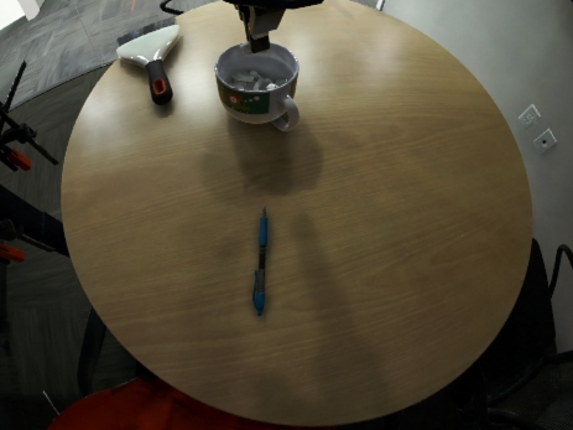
From the look of it, the blue pen @ x=259, y=274 is 340 mm from the camera.
Of the point at x=254, y=4 and the point at x=25, y=238, the one nearer the lens is the point at x=254, y=4.
In the comparison between the point at x=45, y=283 and the point at x=215, y=226, the closer to the camera is the point at x=215, y=226.
Between the point at x=514, y=6 and the point at x=323, y=322, the nearer to the camera turns out to be the point at x=323, y=322.
